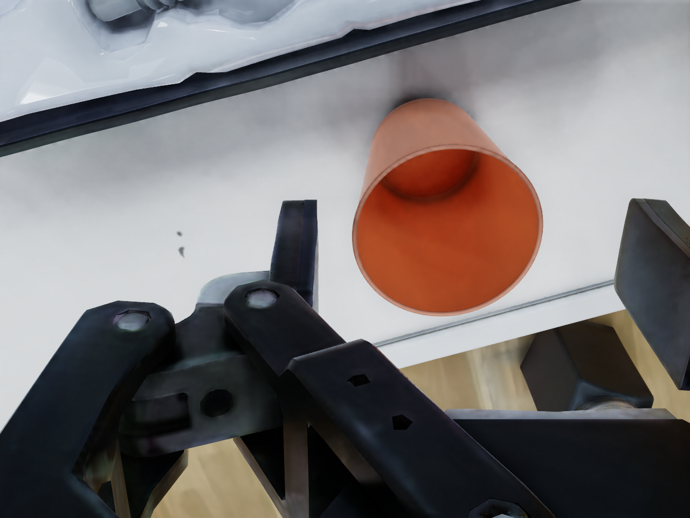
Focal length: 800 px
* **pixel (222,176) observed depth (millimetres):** 220
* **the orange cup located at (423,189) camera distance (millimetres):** 222
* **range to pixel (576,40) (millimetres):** 205
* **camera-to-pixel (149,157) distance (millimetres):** 218
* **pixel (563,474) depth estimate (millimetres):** 92
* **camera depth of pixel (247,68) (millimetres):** 173
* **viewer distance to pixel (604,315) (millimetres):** 379
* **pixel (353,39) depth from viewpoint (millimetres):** 171
